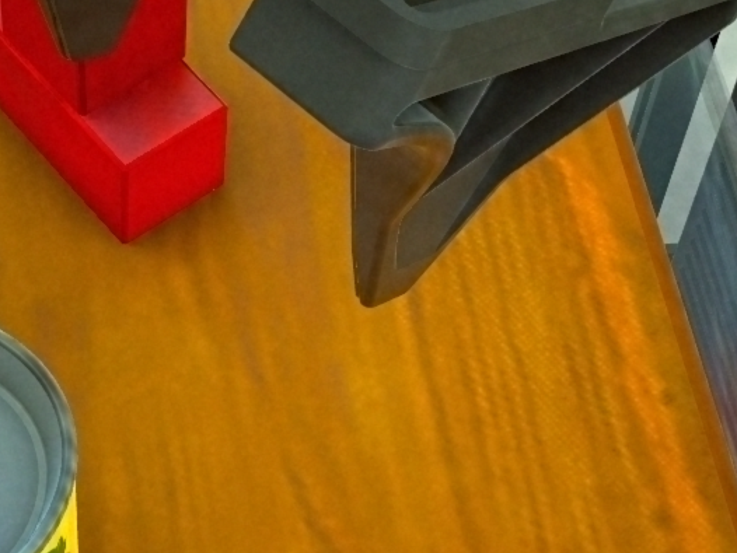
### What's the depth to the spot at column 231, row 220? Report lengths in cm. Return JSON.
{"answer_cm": 53.6}

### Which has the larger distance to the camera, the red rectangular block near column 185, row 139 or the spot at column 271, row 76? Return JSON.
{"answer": "red rectangular block near column 185, row 139"}

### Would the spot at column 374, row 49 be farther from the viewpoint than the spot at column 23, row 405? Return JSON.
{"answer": false}

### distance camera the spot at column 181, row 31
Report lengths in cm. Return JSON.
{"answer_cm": 51.2}

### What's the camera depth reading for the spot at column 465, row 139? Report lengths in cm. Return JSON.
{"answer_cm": 33.9}

